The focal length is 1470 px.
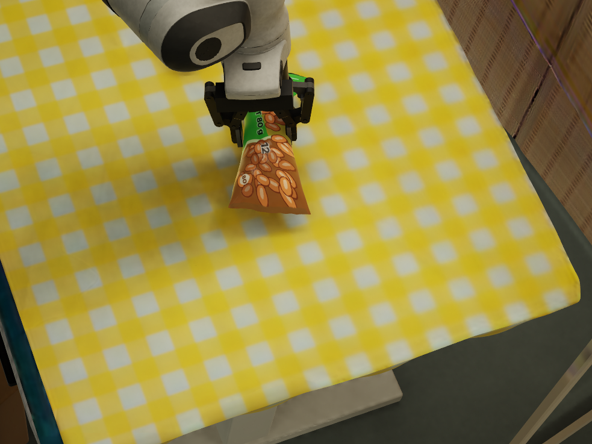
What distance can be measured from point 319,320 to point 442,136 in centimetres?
32.3

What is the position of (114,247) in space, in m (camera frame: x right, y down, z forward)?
(-0.228, 0.032, 1.837)

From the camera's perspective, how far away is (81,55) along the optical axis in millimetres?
1958

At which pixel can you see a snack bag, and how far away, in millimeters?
(259, 185), 1821 millimeters

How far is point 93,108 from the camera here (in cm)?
192.4

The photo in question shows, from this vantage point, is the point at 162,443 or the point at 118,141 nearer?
the point at 162,443

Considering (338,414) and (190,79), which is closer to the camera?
(190,79)

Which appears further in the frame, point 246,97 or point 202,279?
point 202,279

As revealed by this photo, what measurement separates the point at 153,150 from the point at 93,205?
0.112 m

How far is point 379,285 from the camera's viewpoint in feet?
6.088

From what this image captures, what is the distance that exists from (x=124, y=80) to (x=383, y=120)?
13.72 inches

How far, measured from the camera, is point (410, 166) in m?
1.939

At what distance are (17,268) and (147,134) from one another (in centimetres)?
25.1

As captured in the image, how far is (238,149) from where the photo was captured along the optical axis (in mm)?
1922

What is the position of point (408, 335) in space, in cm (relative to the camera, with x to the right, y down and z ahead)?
(14.0, 14.2, 182.9)

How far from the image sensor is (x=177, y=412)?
1.749 meters

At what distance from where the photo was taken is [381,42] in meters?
2.025

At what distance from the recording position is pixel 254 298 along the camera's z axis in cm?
182.8
